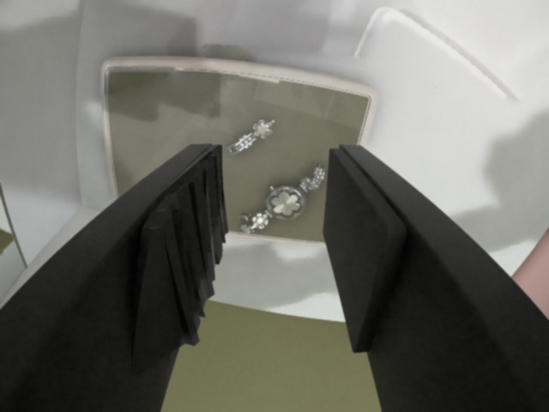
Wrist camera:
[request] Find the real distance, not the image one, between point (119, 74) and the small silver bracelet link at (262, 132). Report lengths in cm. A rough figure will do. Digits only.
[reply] 11
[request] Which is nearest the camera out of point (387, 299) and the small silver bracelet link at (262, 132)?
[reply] point (387, 299)
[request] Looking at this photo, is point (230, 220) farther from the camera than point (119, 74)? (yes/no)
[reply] yes
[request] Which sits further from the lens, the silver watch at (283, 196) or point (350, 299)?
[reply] silver watch at (283, 196)
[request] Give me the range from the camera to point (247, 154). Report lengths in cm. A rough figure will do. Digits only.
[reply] 19
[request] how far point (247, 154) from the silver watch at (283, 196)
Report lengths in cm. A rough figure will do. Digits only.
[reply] 4
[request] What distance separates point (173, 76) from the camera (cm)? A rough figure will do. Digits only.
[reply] 16
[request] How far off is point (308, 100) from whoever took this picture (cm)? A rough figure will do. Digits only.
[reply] 16
